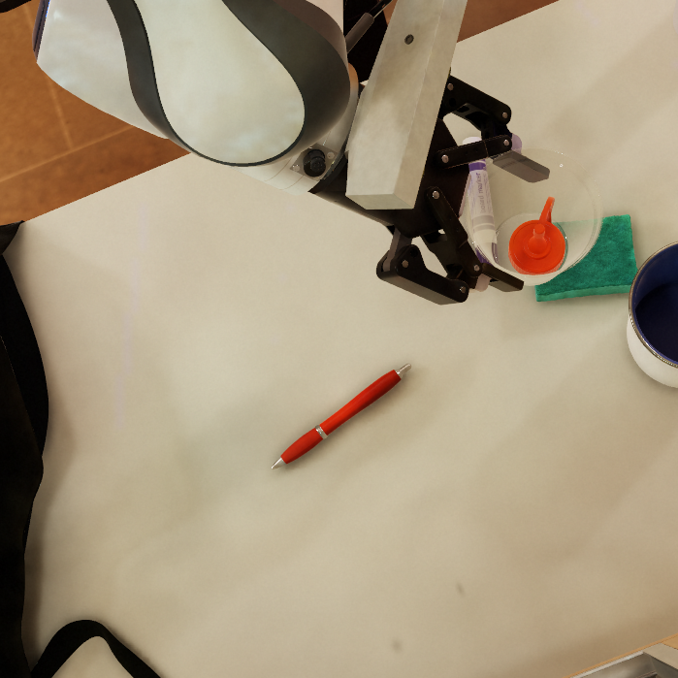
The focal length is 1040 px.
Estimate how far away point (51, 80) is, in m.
1.754
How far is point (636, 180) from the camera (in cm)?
84.6
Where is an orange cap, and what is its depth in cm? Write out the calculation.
Location: (535, 249)
Edge pixels: (509, 244), (560, 232)
Apparent size = √((560 − 509)² + (244 − 232)²) = 52 px
Actual size ≈ 3.8 cm
Distance from the camera = focal length × actual size ÷ apparent size = 1040 × 3.8 ÷ 52 = 76.0 cm
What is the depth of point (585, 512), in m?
0.796
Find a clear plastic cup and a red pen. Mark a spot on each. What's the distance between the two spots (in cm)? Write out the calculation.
Clear plastic cup: at (503, 178), depth ≈ 72.8 cm
Red pen: at (302, 446), depth ≈ 82.2 cm
Offset across the image ≈ 24.5 cm
Depth offset = 82.2 − 72.8 = 9.4 cm
Distance = √(offset across the image² + depth offset²) = √(24.5² + 9.4²) = 26.2 cm
